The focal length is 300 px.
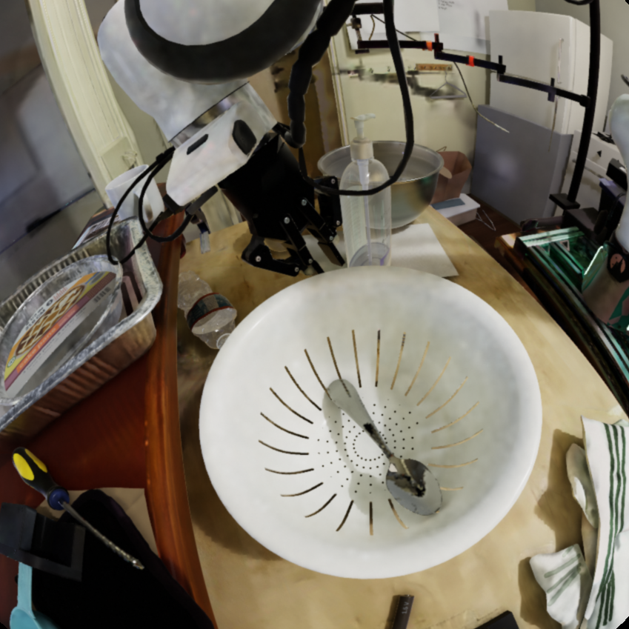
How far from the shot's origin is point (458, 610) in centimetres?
17.9

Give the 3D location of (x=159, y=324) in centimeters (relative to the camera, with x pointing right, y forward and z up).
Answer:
(-16.5, 29.5, -1.1)

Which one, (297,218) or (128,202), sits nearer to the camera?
(297,218)

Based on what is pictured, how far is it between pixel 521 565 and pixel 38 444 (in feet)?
1.736

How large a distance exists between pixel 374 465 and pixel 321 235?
26.1 centimetres

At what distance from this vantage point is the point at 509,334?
215 mm

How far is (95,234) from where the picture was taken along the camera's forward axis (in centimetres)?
50.1

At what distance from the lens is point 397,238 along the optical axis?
1.885 ft

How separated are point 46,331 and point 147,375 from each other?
152mm

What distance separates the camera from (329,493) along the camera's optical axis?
0.911 ft

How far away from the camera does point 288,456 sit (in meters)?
0.297

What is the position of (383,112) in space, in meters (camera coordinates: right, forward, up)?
(0.467, 1.697, 1.353)

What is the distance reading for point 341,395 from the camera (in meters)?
0.330

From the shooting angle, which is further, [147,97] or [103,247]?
[103,247]

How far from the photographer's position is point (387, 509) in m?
0.251

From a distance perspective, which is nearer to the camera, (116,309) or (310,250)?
(116,309)

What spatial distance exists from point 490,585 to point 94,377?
0.451m
